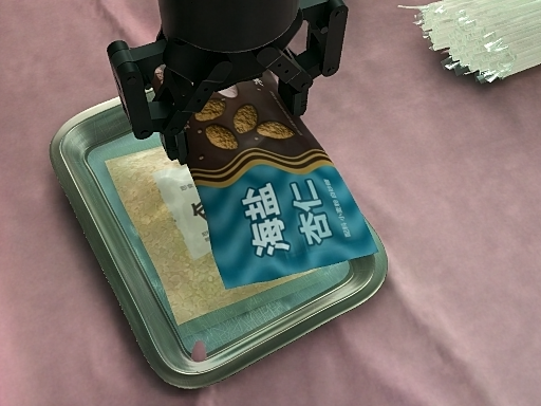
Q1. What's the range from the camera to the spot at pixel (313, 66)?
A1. The spot at pixel (313, 66) sits about 16.5 inches away.

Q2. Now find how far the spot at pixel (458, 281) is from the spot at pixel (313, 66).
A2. About 7.7 inches.

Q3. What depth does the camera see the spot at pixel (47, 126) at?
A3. 22.1 inches.

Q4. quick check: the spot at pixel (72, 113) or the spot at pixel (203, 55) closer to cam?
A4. The closer one is the spot at pixel (203, 55).

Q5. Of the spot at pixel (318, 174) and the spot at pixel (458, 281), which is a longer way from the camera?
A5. Looks like the spot at pixel (458, 281).

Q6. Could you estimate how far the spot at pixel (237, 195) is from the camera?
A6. Looks like 16.0 inches.

